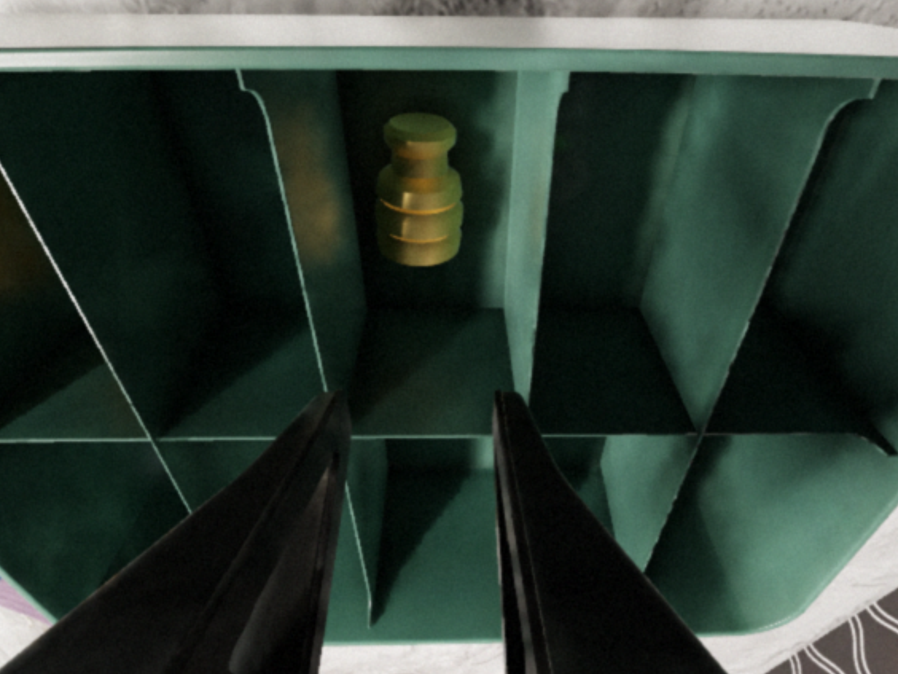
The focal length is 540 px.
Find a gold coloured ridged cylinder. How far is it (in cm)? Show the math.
Location: (416, 211)
Endpoints: (419, 113), (419, 266)
Apparent span = 266 - 113 = 153 px
Physical span ~ 4.7 cm
Distance from the camera = focal length * physical span / apparent span = 540 * 4.7 / 153 = 16.6 cm
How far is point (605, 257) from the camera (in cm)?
21.4
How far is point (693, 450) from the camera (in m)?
0.180
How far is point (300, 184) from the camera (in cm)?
13.1
